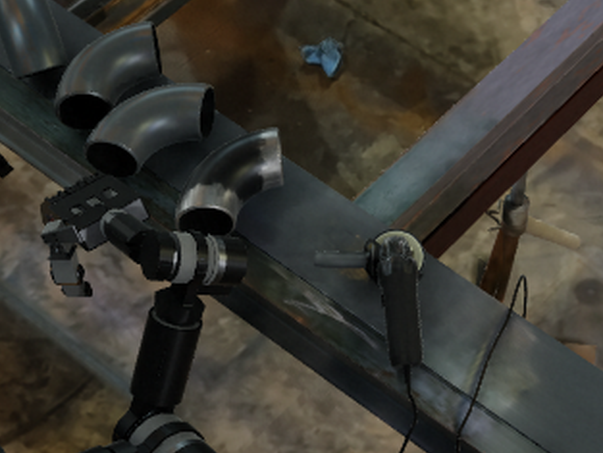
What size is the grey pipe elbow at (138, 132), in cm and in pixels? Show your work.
Real span ≈ 28.0 cm
Edges: (86, 159), (213, 96)
Span in the image = √((213 - 86)² + (159 - 96)²) = 142 px
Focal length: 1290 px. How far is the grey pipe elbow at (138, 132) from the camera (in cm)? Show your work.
Distance = focal length · real span / span in the image = 1290 · 28.0 / 142 = 254.4 cm
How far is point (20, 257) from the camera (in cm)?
387.0
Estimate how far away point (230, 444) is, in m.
3.581
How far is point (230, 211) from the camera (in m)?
2.377
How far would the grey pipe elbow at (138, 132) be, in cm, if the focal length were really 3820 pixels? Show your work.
Distance = focal length · real span / span in the image = 3820 · 28.0 / 142 = 753.2 cm
